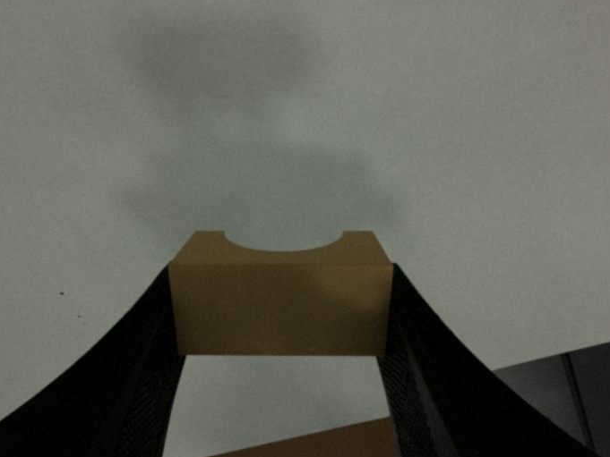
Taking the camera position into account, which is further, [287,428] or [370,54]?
[287,428]

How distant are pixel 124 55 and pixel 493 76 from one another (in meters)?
0.171

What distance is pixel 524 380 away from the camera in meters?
0.716

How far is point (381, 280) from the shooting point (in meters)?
0.095

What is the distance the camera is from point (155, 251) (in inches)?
8.87

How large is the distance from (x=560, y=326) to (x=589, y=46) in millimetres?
169

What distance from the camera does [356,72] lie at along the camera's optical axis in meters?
0.165

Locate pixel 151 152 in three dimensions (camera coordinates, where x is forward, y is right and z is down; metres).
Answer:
(0.190, -0.083, -0.041)

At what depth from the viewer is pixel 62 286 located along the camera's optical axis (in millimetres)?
246

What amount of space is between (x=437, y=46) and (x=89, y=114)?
6.81 inches

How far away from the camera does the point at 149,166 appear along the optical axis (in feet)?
0.639

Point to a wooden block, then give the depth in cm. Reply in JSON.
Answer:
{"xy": [208, 291], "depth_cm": 9.5}

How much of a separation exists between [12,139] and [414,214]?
225 mm

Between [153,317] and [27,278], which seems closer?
[153,317]

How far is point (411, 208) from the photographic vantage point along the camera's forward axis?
200mm

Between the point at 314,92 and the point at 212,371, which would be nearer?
the point at 314,92

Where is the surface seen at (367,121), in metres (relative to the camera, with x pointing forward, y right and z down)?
(0.176, 0.031, -0.053)

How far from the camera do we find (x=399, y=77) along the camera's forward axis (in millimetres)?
165
